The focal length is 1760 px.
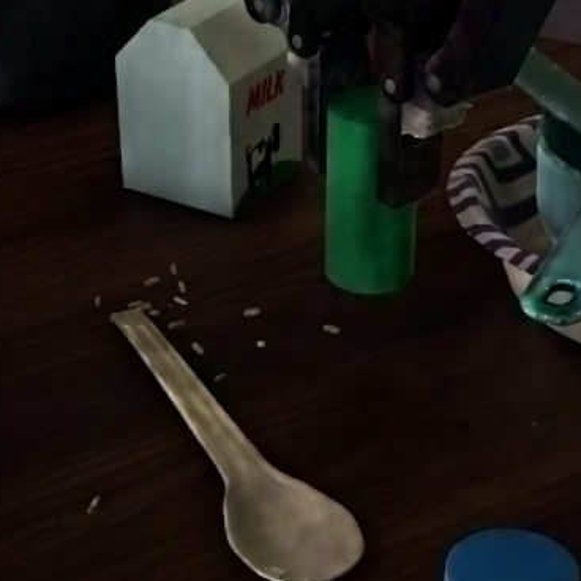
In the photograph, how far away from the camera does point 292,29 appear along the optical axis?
54.1cm

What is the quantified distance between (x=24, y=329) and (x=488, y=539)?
0.242 metres

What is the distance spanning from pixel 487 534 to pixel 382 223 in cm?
17.4

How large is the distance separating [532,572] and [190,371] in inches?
7.73

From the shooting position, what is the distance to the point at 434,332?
58.8 centimetres

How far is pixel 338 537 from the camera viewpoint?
48.5 centimetres

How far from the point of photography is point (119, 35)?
0.732 meters

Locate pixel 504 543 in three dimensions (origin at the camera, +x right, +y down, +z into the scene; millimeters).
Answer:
(48, 57, 392)

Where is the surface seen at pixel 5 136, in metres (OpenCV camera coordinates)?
(-0.116, -0.063, 0.722)

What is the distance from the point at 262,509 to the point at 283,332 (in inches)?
4.01

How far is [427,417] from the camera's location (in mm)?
543

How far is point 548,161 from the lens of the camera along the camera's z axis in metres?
0.574

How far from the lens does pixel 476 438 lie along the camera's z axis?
534mm

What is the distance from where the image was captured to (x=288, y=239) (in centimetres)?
64.5
